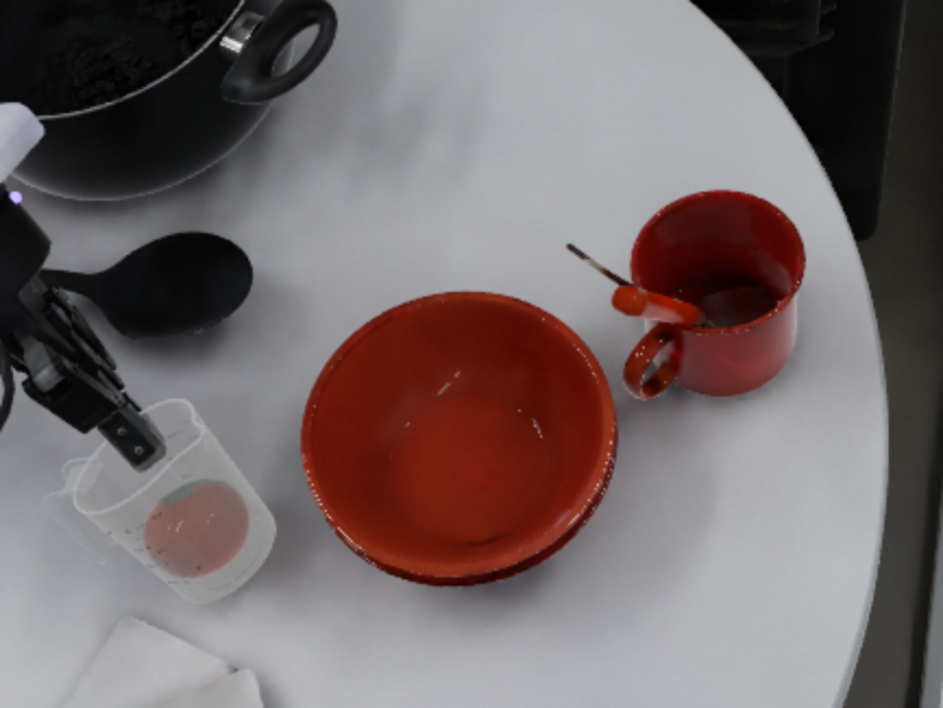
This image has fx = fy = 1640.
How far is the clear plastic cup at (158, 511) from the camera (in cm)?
91.8
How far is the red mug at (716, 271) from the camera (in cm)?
88.7
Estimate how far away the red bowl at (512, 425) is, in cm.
84.9
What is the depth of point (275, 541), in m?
0.922
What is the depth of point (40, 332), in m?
0.838
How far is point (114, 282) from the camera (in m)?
1.023
